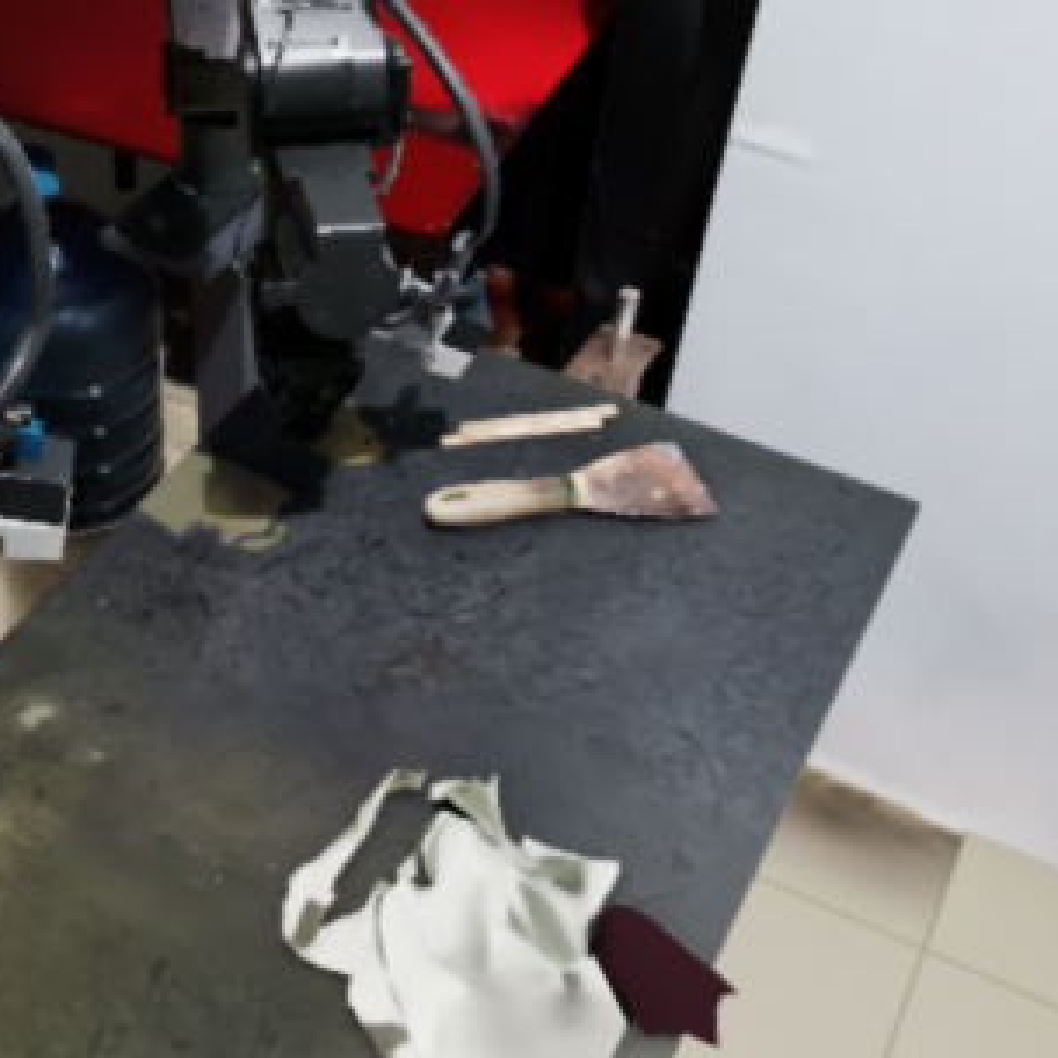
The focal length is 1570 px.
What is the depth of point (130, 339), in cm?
203.2
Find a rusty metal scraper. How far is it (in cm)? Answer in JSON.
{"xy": [656, 475], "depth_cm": 106.4}
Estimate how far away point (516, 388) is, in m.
1.133
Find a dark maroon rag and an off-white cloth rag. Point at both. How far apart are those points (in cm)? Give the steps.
Dark maroon rag: pixel (669, 997), depth: about 78.3 cm
Off-white cloth rag: pixel (447, 930), depth: about 79.1 cm
Offset across the image: about 11.5 cm
Depth offset = 79.1 - 78.3 = 0.8 cm
Straight-line distance = sqrt(offset across the image^2 + depth offset^2) = sqrt(11.5^2 + 0.8^2) = 11.5 cm
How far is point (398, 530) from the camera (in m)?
1.021
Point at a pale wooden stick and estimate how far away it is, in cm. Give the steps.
Pixel: (565, 422)
Edge pixels: (442, 436), (619, 413)
Apparent size = sqrt((619 - 442)^2 + (436 - 413)^2) = 178 px
True size: about 13.0 cm
Distance from the camera = focal length * true size / apparent size = 1570 * 13.0 / 178 = 114.7 cm
